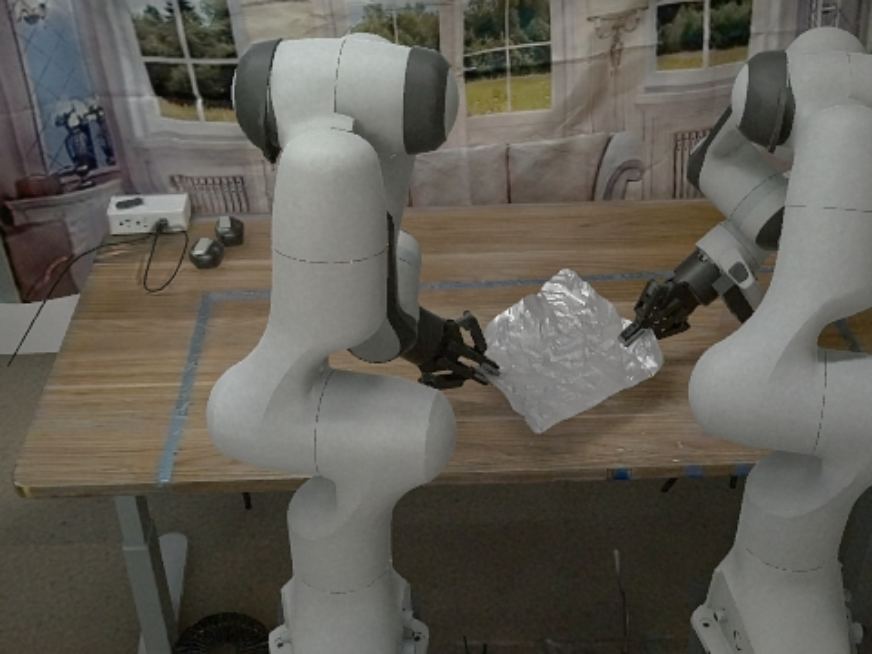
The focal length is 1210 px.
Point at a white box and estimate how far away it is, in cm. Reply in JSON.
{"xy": [140, 217], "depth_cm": 219.5}
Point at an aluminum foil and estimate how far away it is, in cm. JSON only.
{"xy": [584, 371], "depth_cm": 177.0}
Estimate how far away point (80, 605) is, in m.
2.60
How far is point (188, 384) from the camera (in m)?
1.86
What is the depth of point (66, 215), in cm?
224.9
